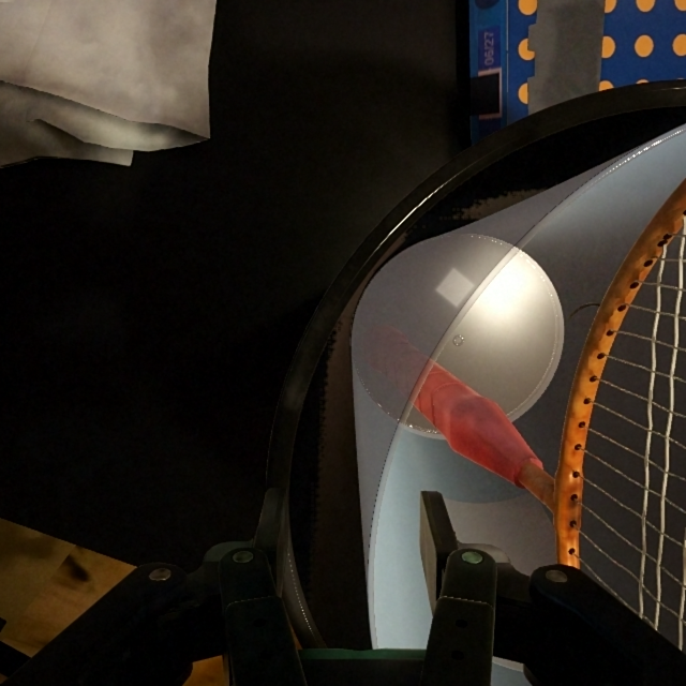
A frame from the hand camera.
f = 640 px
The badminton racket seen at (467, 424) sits 10.8 in from the camera.
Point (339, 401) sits 15.1 in from the camera.
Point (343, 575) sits 11.0 in from the camera.
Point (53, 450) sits 19.0 in from the camera.
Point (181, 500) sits 19.8 in from the camera.
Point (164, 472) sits 19.5 in from the camera.
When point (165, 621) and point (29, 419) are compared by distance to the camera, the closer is point (165, 621).
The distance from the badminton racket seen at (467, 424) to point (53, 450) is 13.7 in.
